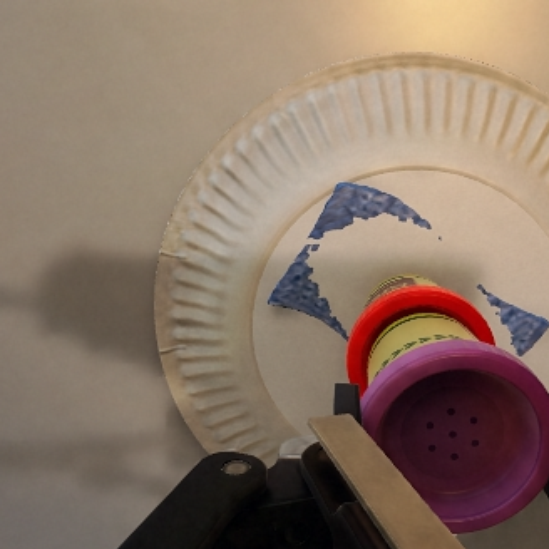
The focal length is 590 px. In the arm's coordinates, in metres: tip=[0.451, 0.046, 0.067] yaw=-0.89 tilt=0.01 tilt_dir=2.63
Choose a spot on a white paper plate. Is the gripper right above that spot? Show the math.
White paper plate: pixel (415, 119)
Spot straight below the gripper: (427, 375)
Error right in the image ~ -0.002 m
Error up in the image ~ 0.083 m
Image right, in the arm's axes = (cos(yaw), sin(yaw)) = (cos(-0.89), sin(-0.89)) = (0.629, -0.777)
Image up, in the arm's axes = (-sin(yaw), cos(yaw)) = (0.777, 0.629)
Move = error right * image right + error up * image up = -0.002 * (0.629, -0.777) + 0.083 * (0.777, 0.629) = (0.063, 0.054) m
Target = tip + move = (0.451, 0.046) + (0.063, 0.054) = (0.514, 0.100) m
Distance to move = sqrt(0.063**2 + 0.054**2) = 0.083 m
Lined up (within 0.02 m)? 0.083 >= 0.02, so no
